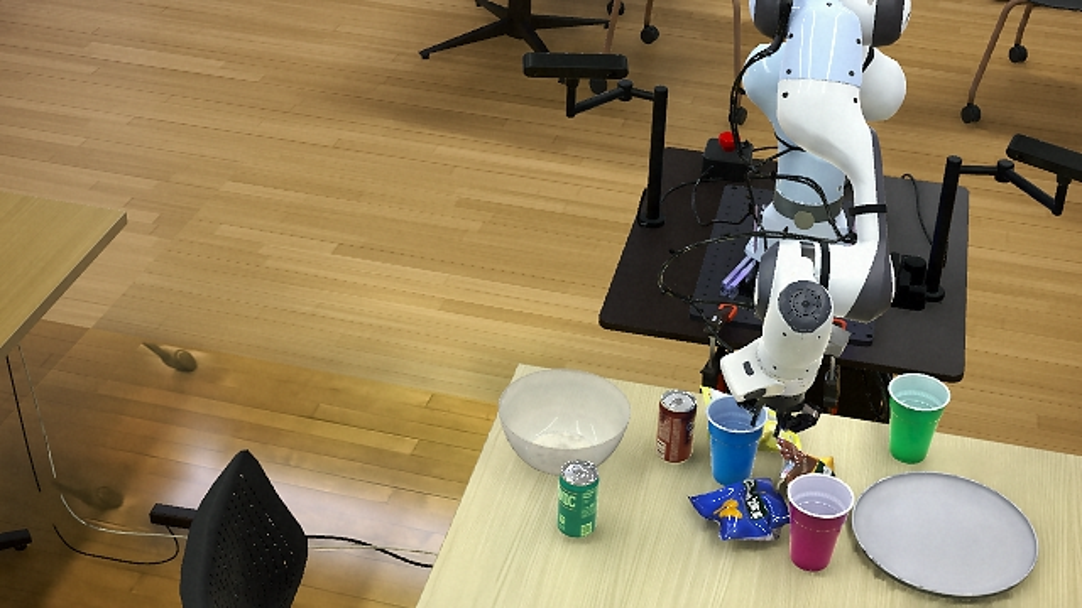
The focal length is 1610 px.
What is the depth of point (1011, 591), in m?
2.25
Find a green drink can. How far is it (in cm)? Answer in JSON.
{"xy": [582, 480], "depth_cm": 225.7}
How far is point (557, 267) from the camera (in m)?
4.28
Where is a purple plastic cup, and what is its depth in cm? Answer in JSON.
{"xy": [822, 504], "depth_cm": 227.5}
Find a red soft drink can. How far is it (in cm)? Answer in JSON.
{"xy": [673, 448], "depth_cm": 243.0}
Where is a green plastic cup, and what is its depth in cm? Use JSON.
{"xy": [910, 416], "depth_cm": 241.0}
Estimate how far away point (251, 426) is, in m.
3.66
